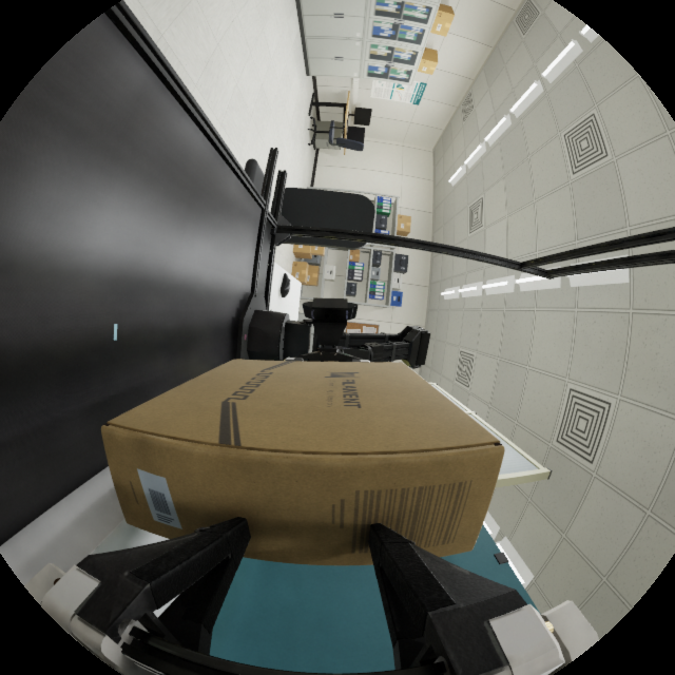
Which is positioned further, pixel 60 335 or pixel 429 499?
pixel 60 335

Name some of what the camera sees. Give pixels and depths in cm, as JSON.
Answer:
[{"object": "brown cardboard box", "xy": [310, 455], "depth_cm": 10.3}]

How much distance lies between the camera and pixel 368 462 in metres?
0.099

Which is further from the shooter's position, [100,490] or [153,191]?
[153,191]

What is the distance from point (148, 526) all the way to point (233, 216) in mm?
491

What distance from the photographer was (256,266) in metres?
0.619

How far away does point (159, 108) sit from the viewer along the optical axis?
17.7 cm

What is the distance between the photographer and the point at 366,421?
0.451 feet

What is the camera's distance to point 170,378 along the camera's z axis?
316mm

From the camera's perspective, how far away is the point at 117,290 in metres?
0.203

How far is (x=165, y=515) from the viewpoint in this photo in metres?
0.104

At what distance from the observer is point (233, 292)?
51.9 cm

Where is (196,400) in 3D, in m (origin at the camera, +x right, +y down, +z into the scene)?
(-0.089, 0.040, 0.157)

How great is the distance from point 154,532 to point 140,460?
0.173ft

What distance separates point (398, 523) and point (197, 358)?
1.262 ft

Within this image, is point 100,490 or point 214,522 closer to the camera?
point 214,522

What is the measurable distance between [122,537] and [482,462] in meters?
0.248

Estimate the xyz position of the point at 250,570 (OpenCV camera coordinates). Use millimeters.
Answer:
(-151, 402, 341)
